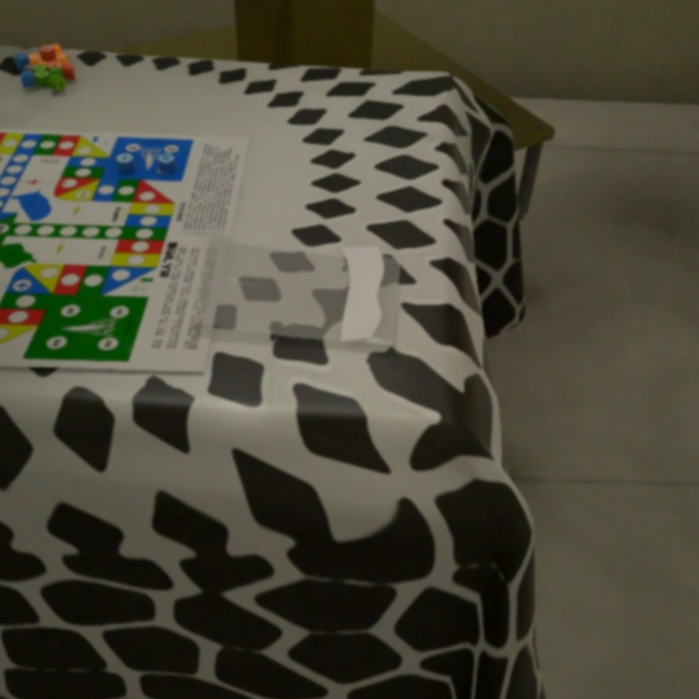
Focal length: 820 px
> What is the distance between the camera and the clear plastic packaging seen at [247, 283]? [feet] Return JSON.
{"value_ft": 1.5}
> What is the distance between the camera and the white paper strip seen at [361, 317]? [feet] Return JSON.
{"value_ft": 1.5}
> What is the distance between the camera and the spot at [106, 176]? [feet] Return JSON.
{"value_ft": 1.8}
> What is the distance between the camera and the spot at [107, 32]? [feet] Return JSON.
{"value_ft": 5.4}
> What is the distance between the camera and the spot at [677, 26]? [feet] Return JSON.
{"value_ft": 5.3}
